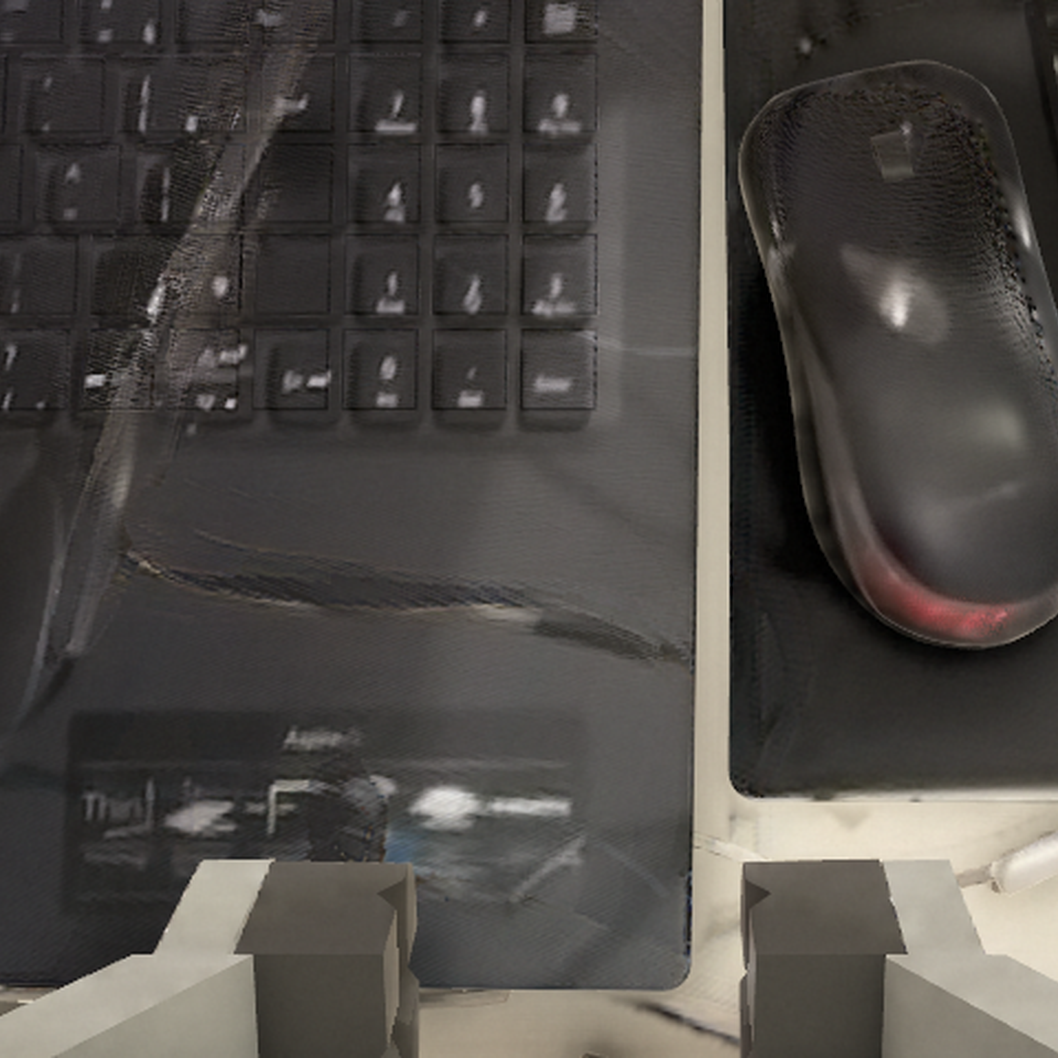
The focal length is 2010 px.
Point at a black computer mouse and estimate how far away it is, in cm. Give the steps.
Position in the image: (920, 285)
Opposite edges: (851, 72), (995, 645)
Apparent span = √((995 - 851)² + (645 - 72)²) = 591 px
Real span ≈ 11.4 cm
Distance = focal length · real span / apparent span = 2010 · 11.4 / 591 = 38.8 cm
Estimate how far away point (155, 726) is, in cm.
37.3
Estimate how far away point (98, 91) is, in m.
0.389
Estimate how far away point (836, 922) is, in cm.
13.0
